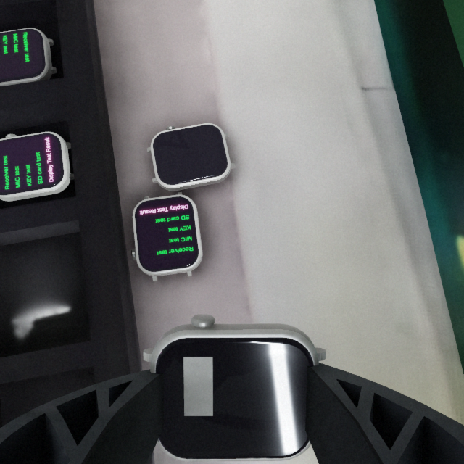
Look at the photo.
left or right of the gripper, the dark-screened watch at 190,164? Left.
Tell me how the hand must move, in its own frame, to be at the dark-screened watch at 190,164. 2.5 centimeters to the left, then 6.2 centimeters up, then 13.9 centimeters forward.
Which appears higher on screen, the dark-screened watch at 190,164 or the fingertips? The dark-screened watch at 190,164.
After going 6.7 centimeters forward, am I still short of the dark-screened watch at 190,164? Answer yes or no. Yes.
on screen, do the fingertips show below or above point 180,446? Above.
